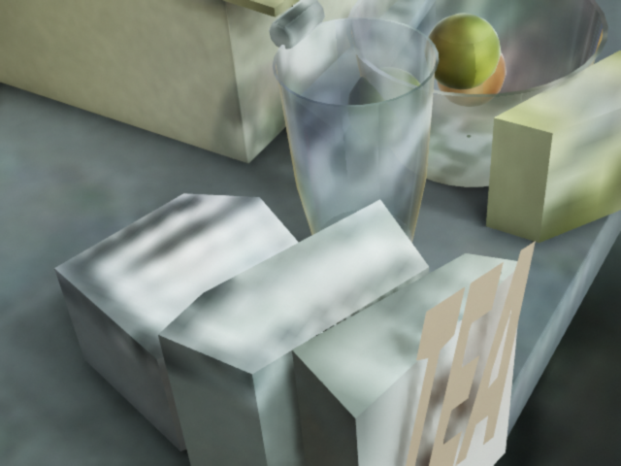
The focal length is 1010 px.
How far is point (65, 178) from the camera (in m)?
0.588
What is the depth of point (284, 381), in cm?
34.8
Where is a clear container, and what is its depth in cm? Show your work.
Position in the image: (343, 141)
Endpoints: (284, 115), (430, 126)
Size in the image = sqrt((430 - 284)^2 + (126 - 115)^2) = 146 px
Actual size: about 6.7 cm
Distance = focal length * actual size / size in the image = 1010 * 6.7 / 146 = 46.3 cm
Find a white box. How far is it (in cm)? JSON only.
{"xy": [394, 344], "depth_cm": 32.6}
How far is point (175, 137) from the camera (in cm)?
60.5
